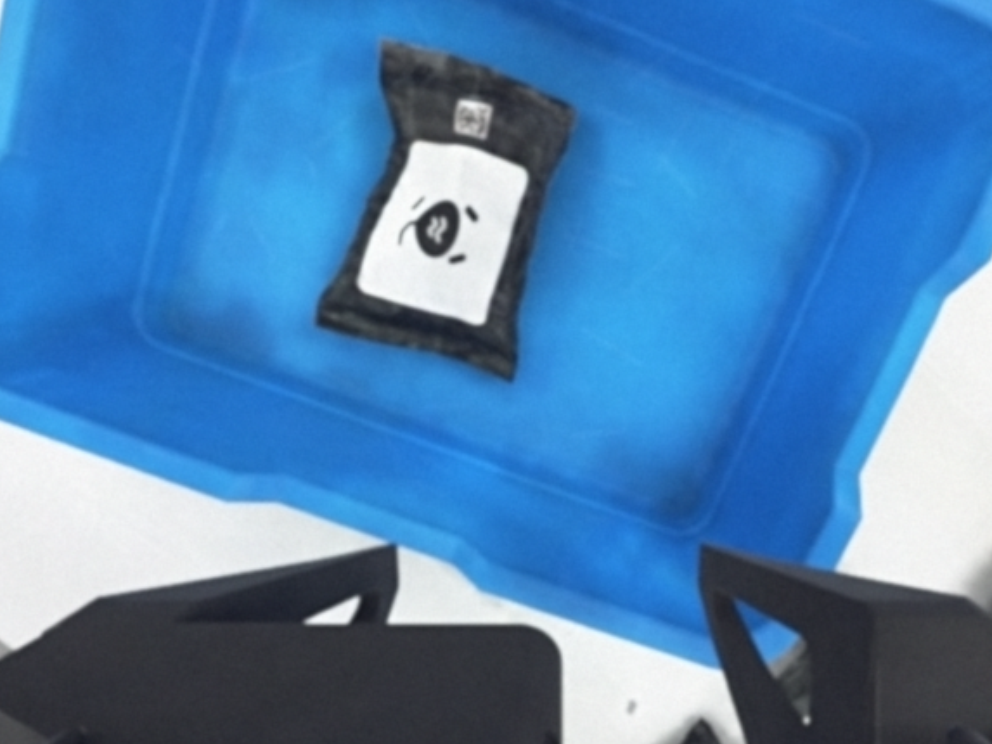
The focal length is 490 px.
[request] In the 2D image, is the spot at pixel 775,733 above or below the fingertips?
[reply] In the 2D image, the spot at pixel 775,733 is below the fingertips.
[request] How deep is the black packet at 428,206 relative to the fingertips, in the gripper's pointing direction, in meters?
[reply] Around 0.071 m forward.
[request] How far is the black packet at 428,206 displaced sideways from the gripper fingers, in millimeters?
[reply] Close to 50 mm left.
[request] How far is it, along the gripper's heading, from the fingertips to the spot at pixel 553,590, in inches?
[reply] Still 1.0 in.
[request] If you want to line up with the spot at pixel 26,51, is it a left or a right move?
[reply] Confirmed: left.
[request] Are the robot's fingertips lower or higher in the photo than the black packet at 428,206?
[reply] The robot's fingertips are lower in the photo.
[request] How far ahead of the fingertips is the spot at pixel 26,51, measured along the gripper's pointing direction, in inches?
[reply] Around 1.4 in to go.
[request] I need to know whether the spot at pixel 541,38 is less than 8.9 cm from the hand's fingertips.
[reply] Nope.
